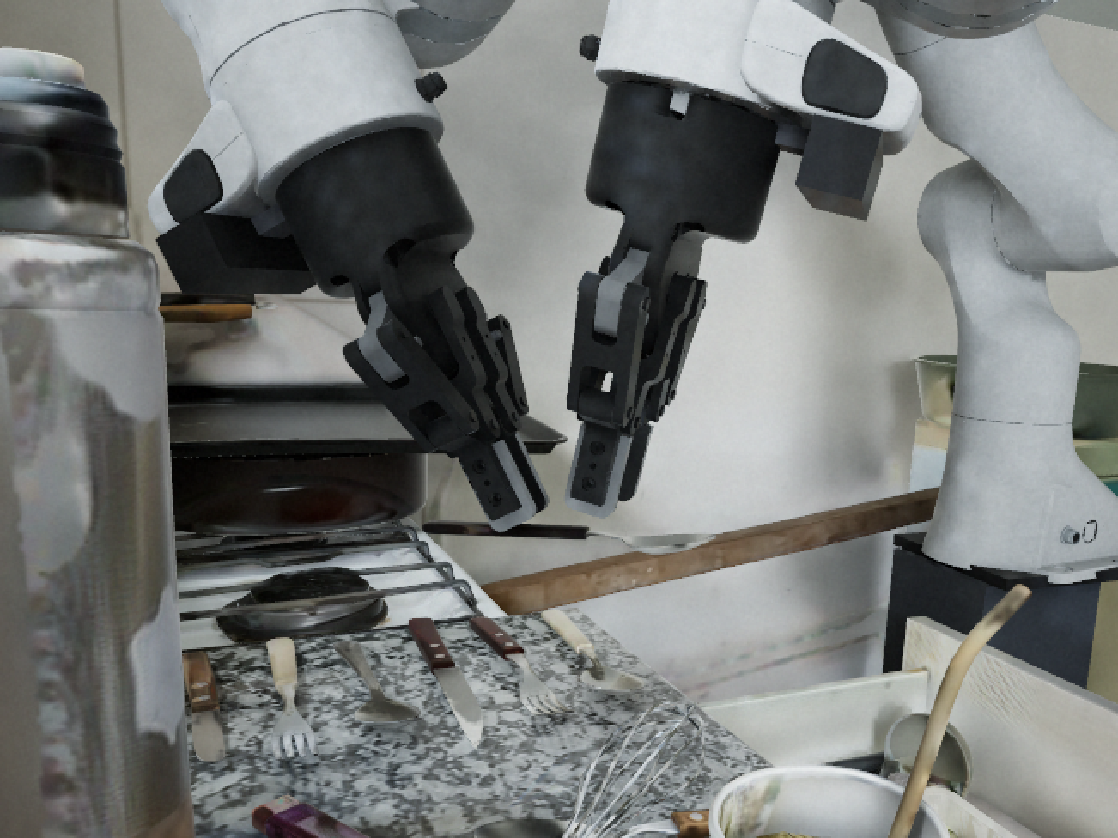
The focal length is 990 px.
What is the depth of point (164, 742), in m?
0.36
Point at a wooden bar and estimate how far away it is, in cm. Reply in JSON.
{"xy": [656, 567], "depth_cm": 110.4}
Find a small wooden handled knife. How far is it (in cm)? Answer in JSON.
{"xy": [203, 698], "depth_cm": 56.5}
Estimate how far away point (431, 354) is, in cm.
42.4
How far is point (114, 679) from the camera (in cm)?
33.9
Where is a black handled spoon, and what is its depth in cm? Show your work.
Pixel: (529, 531)
Opposite edges: (422, 526), (698, 545)
Size in pixels = √((698 - 422)² + (545 - 526)²) = 277 px
Physical size ≈ 13.0 cm
Distance = focal length × physical size / size in pixels = 990 × 13.0 / 277 = 46.5 cm
